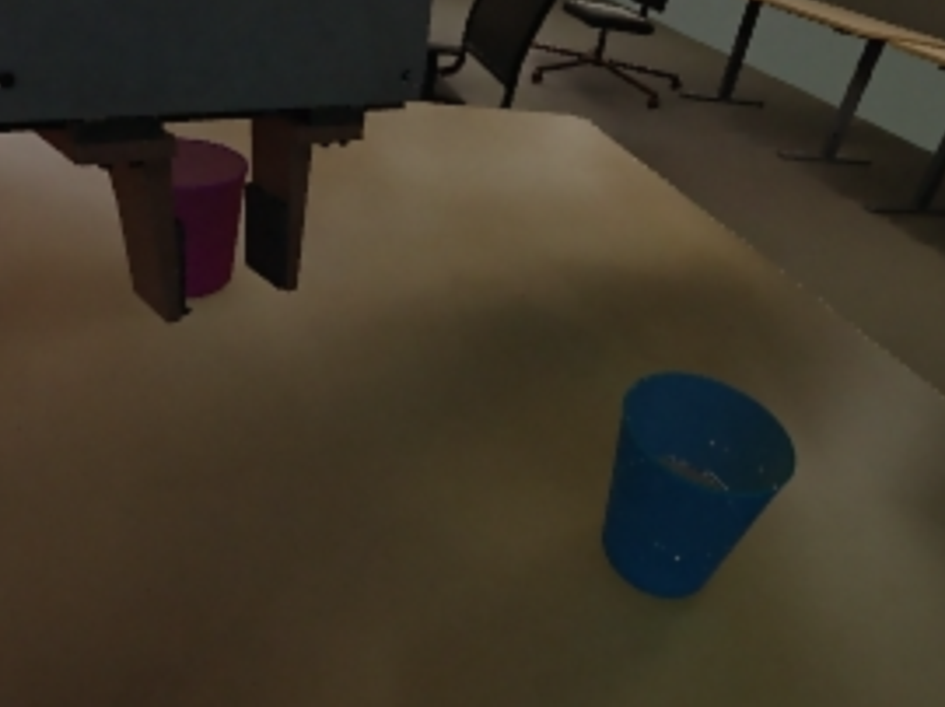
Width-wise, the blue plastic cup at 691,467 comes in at 64mm.
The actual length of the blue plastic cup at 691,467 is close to 98mm.
